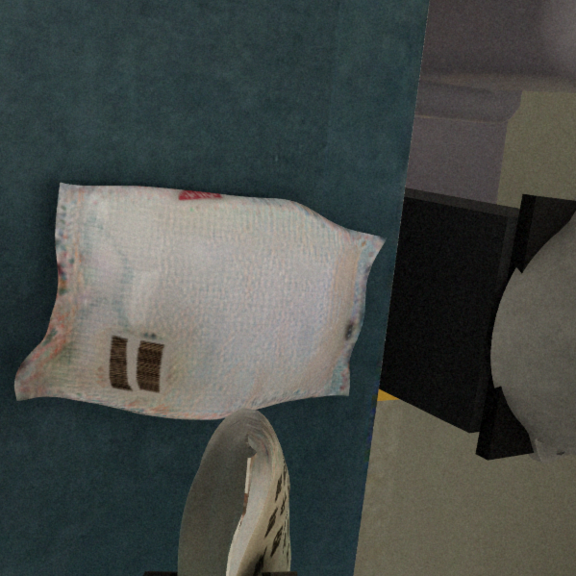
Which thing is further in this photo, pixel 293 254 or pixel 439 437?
pixel 439 437

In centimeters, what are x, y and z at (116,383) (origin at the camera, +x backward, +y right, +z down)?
(-33.9, -7.1, 3.9)

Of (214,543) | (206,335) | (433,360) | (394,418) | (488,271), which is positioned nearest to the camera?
(214,543)

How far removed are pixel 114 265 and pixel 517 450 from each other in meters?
0.33

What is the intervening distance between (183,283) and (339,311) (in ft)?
0.30

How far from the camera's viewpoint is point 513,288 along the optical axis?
0.50 meters

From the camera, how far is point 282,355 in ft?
1.26

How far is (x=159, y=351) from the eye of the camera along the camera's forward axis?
340mm

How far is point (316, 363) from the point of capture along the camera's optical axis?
403 mm

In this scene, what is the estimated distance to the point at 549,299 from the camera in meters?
0.49

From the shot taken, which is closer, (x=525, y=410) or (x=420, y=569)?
(x=525, y=410)

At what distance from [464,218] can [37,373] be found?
305 mm

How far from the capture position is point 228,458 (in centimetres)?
13.6

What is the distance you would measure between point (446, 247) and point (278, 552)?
0.39 m

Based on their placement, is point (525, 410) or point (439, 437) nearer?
point (525, 410)

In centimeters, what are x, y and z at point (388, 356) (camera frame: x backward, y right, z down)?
(-58.7, 7.2, 4.9)

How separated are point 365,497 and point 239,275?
1.30m

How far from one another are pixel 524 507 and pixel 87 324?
175.1cm

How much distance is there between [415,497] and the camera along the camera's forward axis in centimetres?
166.5

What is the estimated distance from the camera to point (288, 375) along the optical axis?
1.286 ft

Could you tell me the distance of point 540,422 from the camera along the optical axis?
519mm

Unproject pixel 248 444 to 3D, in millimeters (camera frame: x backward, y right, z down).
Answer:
(-130, -6, 25)

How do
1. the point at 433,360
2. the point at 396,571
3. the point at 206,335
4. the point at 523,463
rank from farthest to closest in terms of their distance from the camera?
1. the point at 523,463
2. the point at 396,571
3. the point at 433,360
4. the point at 206,335
